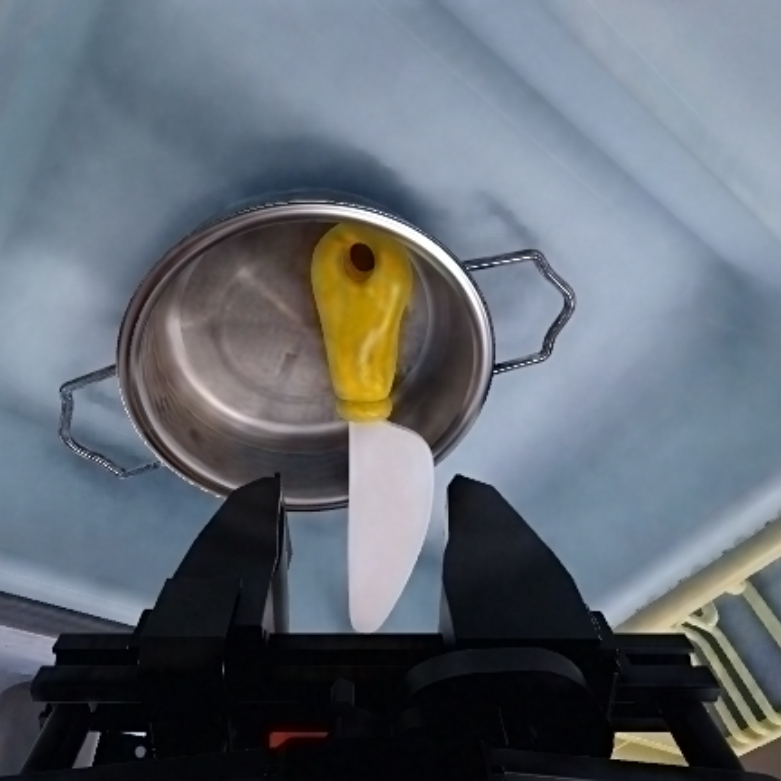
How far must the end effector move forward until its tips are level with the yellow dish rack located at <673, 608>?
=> The yellow dish rack located at <673, 608>: 37 mm.
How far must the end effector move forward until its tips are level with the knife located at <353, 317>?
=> The knife located at <353, 317>: 44 mm.
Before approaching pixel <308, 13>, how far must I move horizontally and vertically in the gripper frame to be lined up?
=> The in-plane displacement from the gripper axis to pixel <308, 13> amounts to 14 mm to the left and 106 mm up.
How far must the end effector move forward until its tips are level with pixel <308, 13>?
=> Pixel <308, 13>: 45 mm.
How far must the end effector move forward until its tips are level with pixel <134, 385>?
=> Pixel <134, 385>: 33 mm.
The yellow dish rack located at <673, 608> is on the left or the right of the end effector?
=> It's right for the yellow dish rack located at <673, 608>.
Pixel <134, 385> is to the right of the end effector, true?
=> no
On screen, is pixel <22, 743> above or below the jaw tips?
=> In the picture, pixel <22, 743> is below the jaw tips.
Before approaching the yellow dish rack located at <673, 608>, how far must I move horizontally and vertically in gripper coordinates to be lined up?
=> The in-plane displacement from the gripper axis to the yellow dish rack located at <673, 608> amounts to 97 mm to the right and 56 mm down.
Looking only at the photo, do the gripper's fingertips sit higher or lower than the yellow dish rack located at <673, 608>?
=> The gripper's fingertips are higher in the photo.
